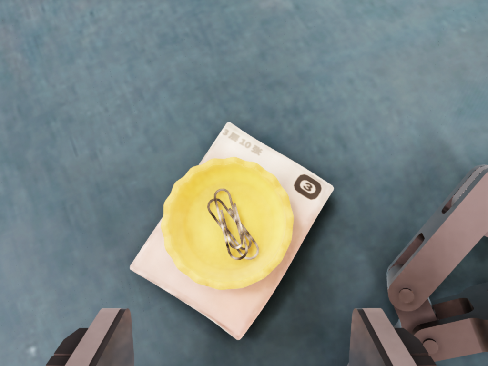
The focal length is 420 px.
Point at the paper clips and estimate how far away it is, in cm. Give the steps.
Position in the image: (236, 222)
Edge pixels: (221, 188), (240, 259)
Apparent size = √((240 − 221)² + (259 − 188)²) = 73 px
Real size ≈ 2.9 cm
Distance = focal length × real size ÷ apparent size = 420 × 2.9 ÷ 73 = 16.7 cm
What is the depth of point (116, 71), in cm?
20.9
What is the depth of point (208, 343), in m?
0.185
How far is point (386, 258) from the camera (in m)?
0.189
